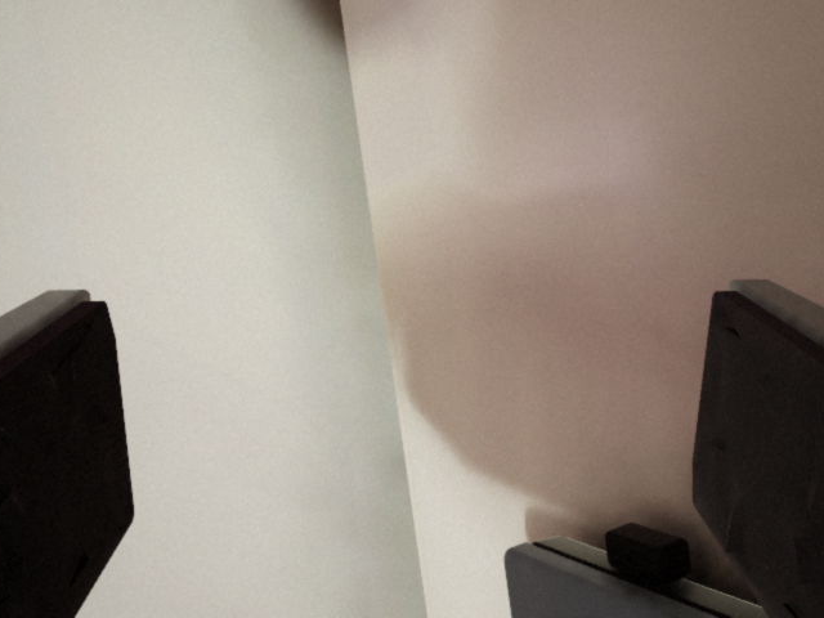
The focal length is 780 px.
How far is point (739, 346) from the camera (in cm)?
7.0
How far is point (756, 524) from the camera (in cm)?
6.8
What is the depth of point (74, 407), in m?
0.067
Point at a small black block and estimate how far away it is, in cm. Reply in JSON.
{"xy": [668, 563], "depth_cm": 14.5}
